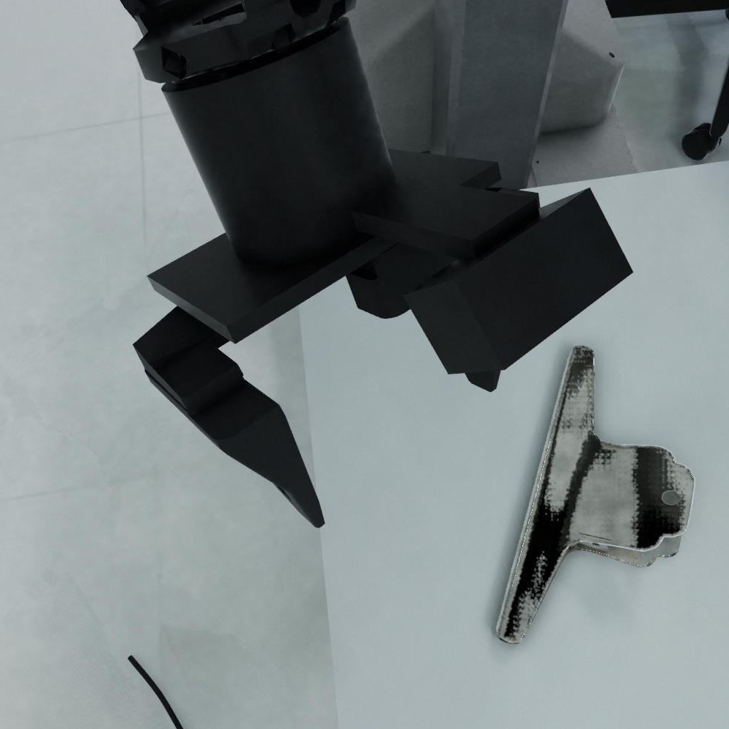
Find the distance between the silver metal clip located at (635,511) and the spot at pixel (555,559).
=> about 4.8 cm
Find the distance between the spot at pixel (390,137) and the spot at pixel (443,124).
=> about 19.4 cm
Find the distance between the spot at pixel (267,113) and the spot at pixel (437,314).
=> about 7.4 cm
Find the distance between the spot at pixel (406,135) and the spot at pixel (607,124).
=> about 32.3 cm
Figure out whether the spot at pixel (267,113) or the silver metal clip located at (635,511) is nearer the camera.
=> the spot at pixel (267,113)
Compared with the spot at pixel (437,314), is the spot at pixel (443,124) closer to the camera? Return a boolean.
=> false
